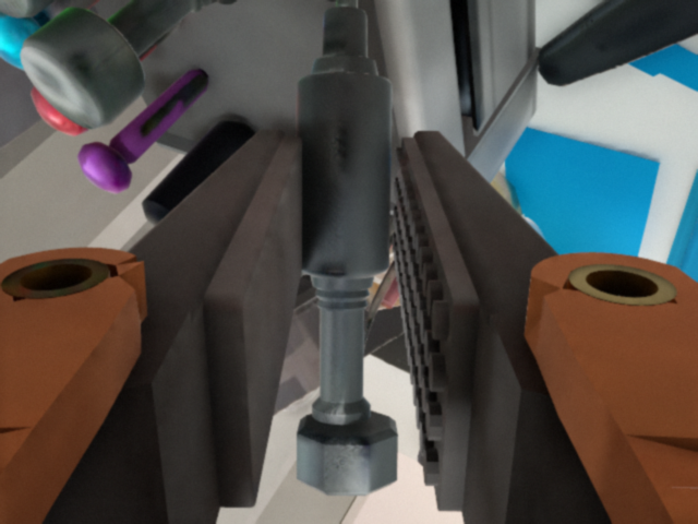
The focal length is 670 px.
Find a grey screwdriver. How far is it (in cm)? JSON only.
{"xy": [344, 169], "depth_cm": 10.2}
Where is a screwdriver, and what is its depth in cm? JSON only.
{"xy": [111, 177], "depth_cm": 18.8}
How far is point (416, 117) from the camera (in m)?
0.180
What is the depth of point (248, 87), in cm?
20.6
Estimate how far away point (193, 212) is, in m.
0.067
